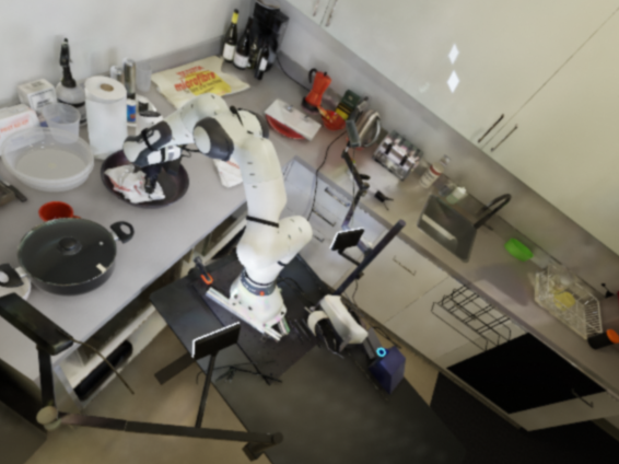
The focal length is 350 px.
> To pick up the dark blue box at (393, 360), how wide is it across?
~0.14 m.
